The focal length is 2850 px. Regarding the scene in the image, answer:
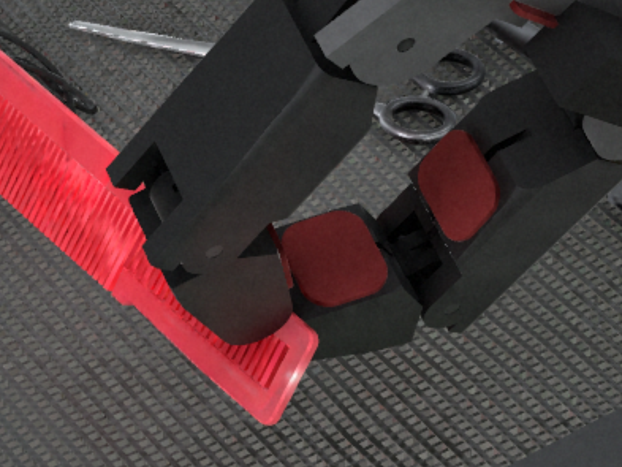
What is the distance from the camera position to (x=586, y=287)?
1076mm

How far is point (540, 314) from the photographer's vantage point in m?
1.06

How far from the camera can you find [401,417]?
3.366 ft

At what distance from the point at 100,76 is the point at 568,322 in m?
0.24

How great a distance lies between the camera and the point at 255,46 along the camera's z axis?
0.84 metres

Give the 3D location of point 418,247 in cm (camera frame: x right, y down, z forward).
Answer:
(3.6, 0.5, 96.2)

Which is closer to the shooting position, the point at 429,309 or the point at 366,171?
the point at 429,309

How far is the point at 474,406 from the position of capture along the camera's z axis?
1029mm

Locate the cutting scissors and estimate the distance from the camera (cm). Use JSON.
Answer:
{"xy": [470, 59], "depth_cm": 117.0}

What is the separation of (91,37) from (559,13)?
0.40 m

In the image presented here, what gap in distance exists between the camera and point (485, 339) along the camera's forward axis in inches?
41.66

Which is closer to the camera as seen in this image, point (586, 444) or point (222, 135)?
point (586, 444)

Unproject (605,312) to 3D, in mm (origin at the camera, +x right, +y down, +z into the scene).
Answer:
(110, 30, 1064)

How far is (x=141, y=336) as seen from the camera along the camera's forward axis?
1062mm

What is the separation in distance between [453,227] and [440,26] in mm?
126

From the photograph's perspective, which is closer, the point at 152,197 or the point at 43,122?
the point at 152,197

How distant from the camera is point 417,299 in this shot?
95.0 cm

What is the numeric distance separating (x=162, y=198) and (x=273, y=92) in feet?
0.20
